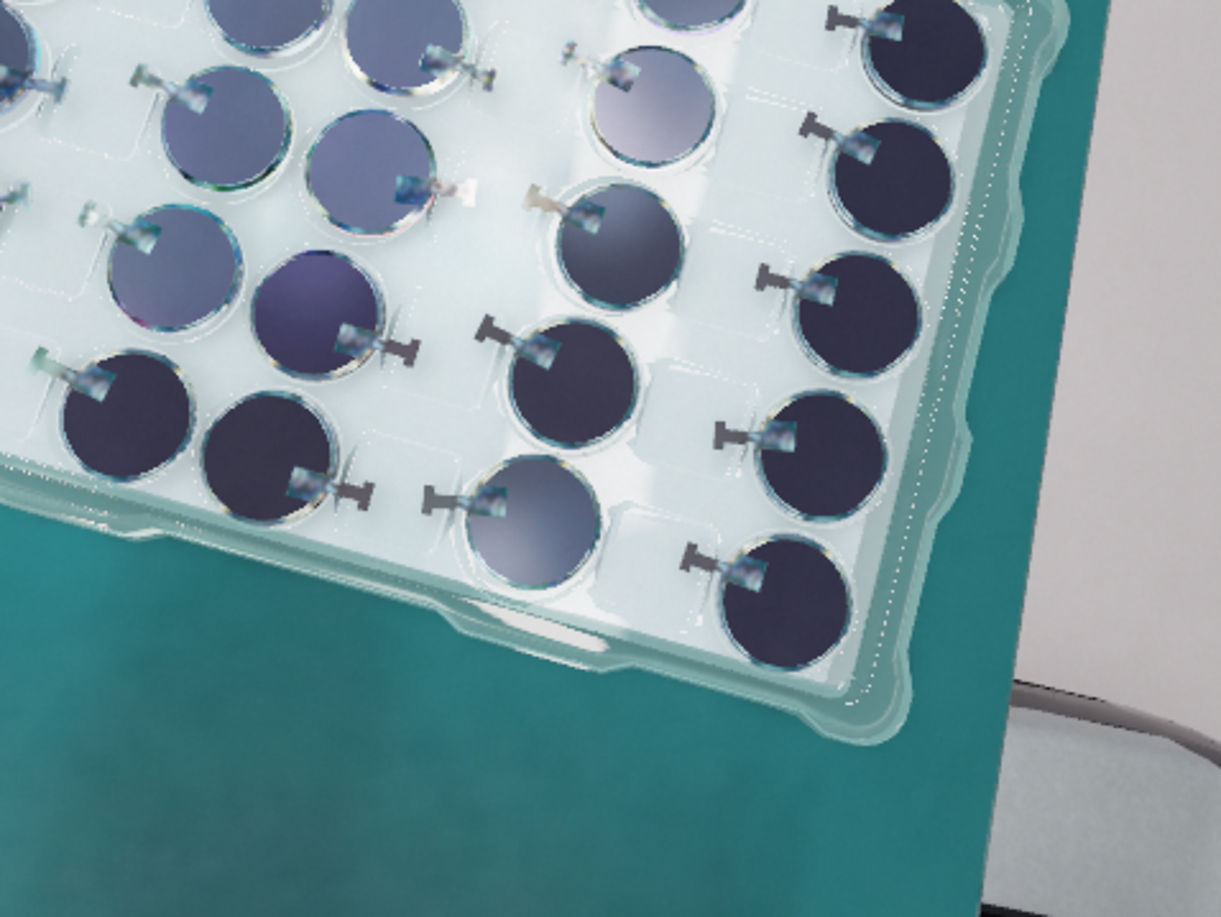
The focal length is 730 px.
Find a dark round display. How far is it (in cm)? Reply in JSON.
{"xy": [831, 468], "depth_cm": 24.6}
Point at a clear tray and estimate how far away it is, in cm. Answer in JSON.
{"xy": [703, 494], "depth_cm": 24.5}
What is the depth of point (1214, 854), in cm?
62.0
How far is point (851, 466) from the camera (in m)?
0.25
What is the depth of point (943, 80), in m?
0.26
